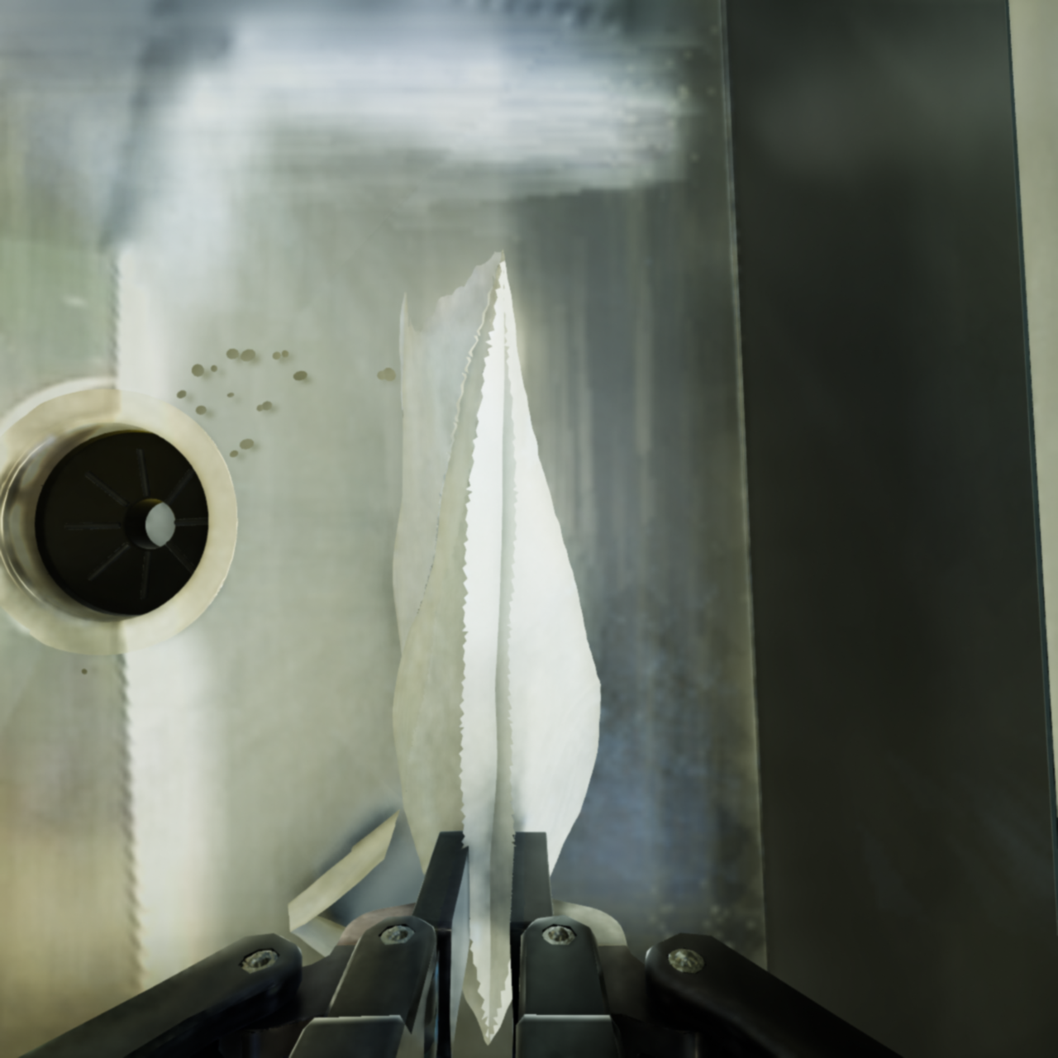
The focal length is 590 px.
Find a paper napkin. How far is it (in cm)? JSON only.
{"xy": [331, 888], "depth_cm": 22.0}
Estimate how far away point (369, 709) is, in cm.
25.2
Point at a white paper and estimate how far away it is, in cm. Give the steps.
Pixel: (518, 614)
Edge pixels: (496, 252), (496, 1032)
Size in the image = 1032 - 252 = 780 px
True size ≈ 15.9 cm
Distance from the camera = focal length · true size / size in the image = 590 · 15.9 / 780 = 12.0 cm
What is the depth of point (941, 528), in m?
0.14
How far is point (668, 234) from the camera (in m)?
0.26
